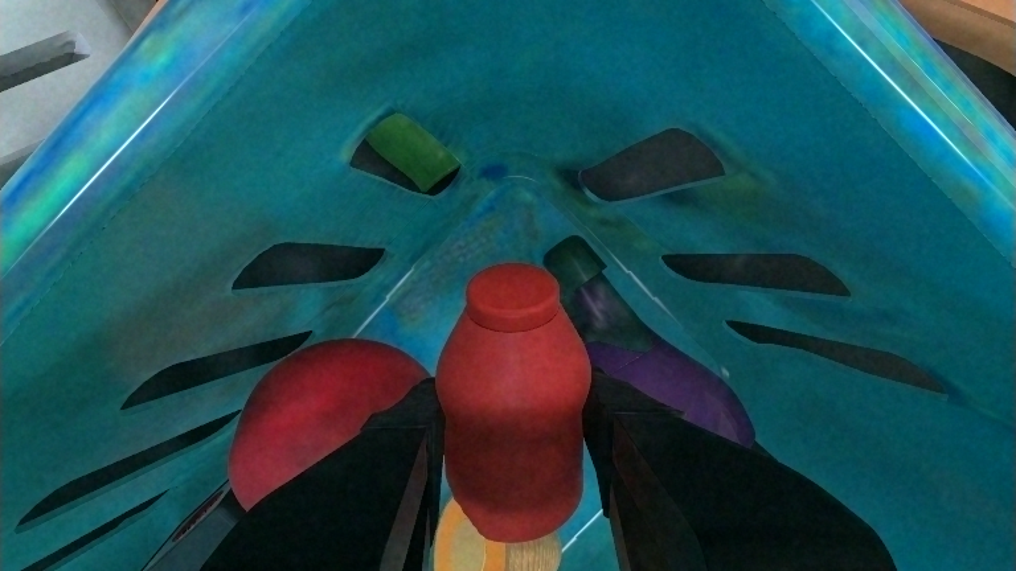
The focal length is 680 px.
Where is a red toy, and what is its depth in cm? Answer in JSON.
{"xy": [532, 415], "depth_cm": 12.5}
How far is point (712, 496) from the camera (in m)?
0.085
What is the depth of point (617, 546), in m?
0.123
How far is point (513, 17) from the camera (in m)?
0.103
